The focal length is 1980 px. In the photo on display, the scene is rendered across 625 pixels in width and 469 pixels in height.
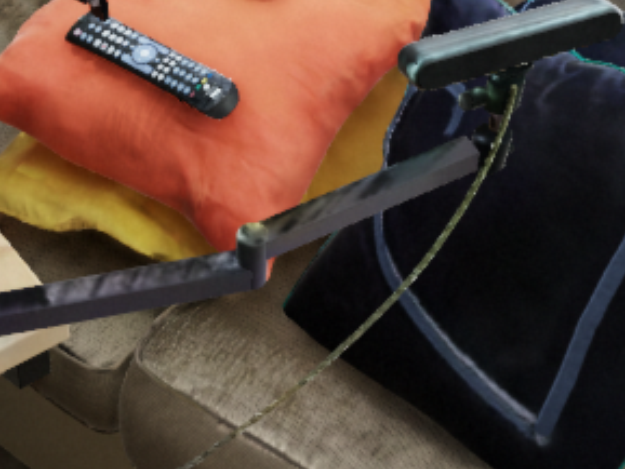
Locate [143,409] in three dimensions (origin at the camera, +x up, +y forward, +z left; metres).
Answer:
(-0.183, 2.073, 0.177)

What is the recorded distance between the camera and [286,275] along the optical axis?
6.990 ft

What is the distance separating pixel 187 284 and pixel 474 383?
0.51 meters

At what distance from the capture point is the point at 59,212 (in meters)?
2.10

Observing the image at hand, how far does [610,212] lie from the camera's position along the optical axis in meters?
1.85

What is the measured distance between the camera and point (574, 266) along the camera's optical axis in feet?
6.12

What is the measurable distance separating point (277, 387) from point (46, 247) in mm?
334

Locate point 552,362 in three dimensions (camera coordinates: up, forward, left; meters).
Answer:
(-0.120, 1.884, -0.226)

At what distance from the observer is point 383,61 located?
7.020ft

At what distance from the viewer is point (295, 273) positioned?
6.996 ft

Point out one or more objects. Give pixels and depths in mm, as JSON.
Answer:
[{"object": "black remote controller", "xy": [115, 52], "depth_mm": 2050}]

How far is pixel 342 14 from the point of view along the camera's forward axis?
2.12 meters

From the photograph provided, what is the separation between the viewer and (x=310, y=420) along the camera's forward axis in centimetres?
199.9
